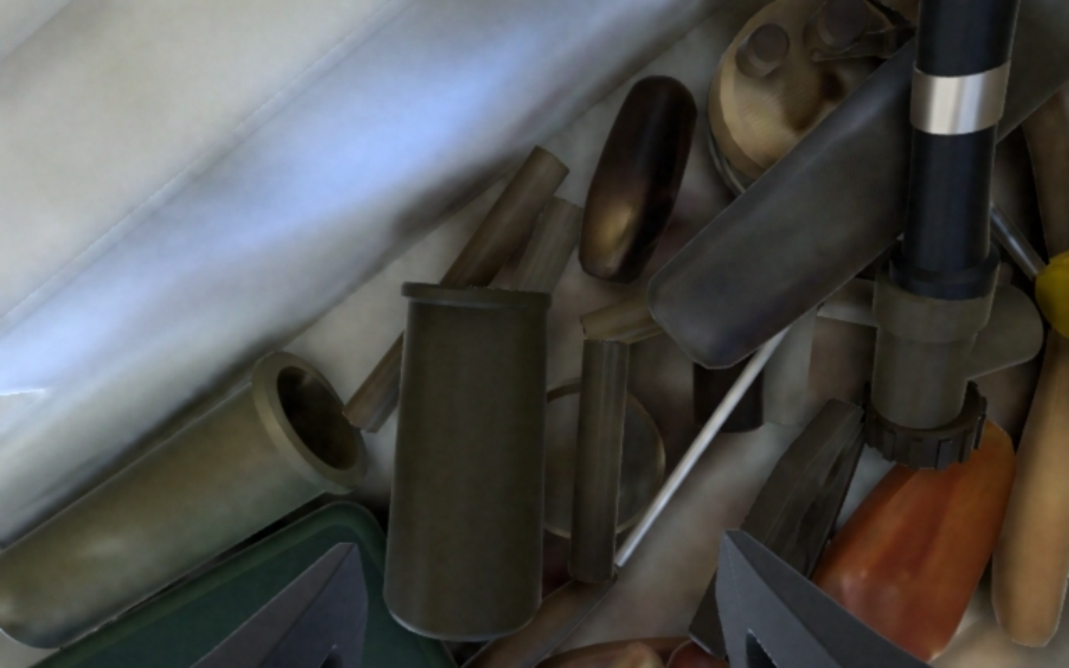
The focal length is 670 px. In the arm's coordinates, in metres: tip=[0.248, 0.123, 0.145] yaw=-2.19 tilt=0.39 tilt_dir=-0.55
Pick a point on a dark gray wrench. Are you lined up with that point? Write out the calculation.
Dark gray wrench: pixel (742, 308)
Spot straight below the gripper: (548, 424)
Error right in the image: about 0.056 m
Error up in the image: about 0.036 m
Image right, in the arm's axes = (cos(yaw), sin(yaw)) = (cos(-2.19), sin(-2.19)) = (-0.580, -0.814)
Image up, in the arm's axes = (-sin(yaw), cos(yaw)) = (0.814, -0.580)
Move = error right * image right + error up * image up = 0.056 * (-0.580, -0.814) + 0.036 * (0.814, -0.580) = (-0.003, -0.066) m
Goal = tip + move = (0.248, 0.123) + (-0.003, -0.066) = (0.245, 0.057) m
Distance to move = sqrt((-0.003)^2 + (-0.066)^2) = 0.066 m
Lined up (within 0.02 m)? 0.066 >= 0.02, so no
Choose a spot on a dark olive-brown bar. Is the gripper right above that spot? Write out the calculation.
Dark olive-brown bar: pixel (595, 372)
Spot straight below the gripper: (548, 424)
Error right in the image: about 0.015 m
Error up in the image: about 0.018 m
Image right, in the arm's axes = (cos(yaw), sin(yaw)) = (cos(-2.19), sin(-2.19)) = (-0.580, -0.814)
Image up, in the arm's axes = (-sin(yaw), cos(yaw)) = (0.814, -0.580)
Move = error right * image right + error up * image up = 0.015 * (-0.580, -0.814) + 0.018 * (0.814, -0.580) = (0.006, -0.023) m
Goal = tip + move = (0.248, 0.123) + (0.006, -0.023) = (0.254, 0.100) m
Distance to move = sqrt(0.006^2 + (-0.023)^2) = 0.024 m
Lined up (within 0.02 m)? 0.024 >= 0.02, so no
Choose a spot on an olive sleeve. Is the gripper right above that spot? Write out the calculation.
Olive sleeve: pixel (177, 497)
Spot straight below the gripper: (548, 424)
Error right in the image: about -0.114 m
Error up in the image: about -0.015 m
Image right, in the arm's axes = (cos(yaw), sin(yaw)) = (cos(-2.19), sin(-2.19)) = (-0.580, -0.814)
Image up, in the arm's axes = (-sin(yaw), cos(yaw)) = (0.814, -0.580)
Move = error right * image right + error up * image up = -0.114 * (-0.580, -0.814) + (-0.015) * (0.814, -0.580) = (0.054, 0.101) m
Goal = tip + move = (0.248, 0.123) + (0.054, 0.101) = (0.302, 0.224) m
Distance to move = sqrt(0.054^2 + 0.101^2) = 0.115 m
Lined up (within 0.02 m)? 0.115 >= 0.02, so no
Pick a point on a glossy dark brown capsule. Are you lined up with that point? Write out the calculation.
Glossy dark brown capsule: pixel (653, 139)
Spot straight below the gripper: (548, 424)
Error right in the image: about 0.036 m
Error up in the image: about 0.089 m
Image right, in the arm's axes = (cos(yaw), sin(yaw)) = (cos(-2.19), sin(-2.19)) = (-0.580, -0.814)
Image up, in the arm's axes = (-sin(yaw), cos(yaw)) = (0.814, -0.580)
Move = error right * image right + error up * image up = 0.036 * (-0.580, -0.814) + 0.089 * (0.814, -0.580) = (0.052, -0.081) m
Goal = tip + move = (0.248, 0.123) + (0.052, -0.081) = (0.300, 0.042) m
Distance to move = sqrt(0.052^2 + (-0.081)^2) = 0.096 m
Lined up (within 0.02 m)? 0.096 >= 0.02, so no
